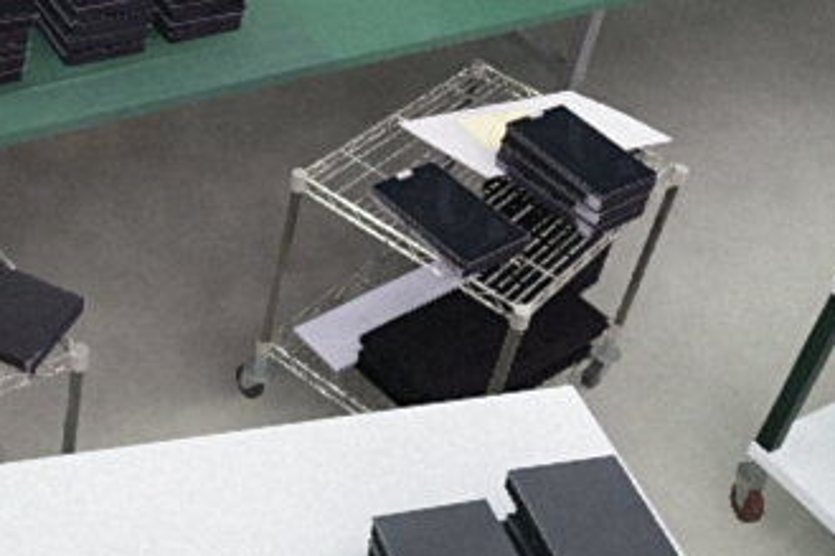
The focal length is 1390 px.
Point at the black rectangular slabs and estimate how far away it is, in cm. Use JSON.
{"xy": [620, 181], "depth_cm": 240.2}
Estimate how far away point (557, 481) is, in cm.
173.0
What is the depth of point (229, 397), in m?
2.770
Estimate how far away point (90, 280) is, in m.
2.993
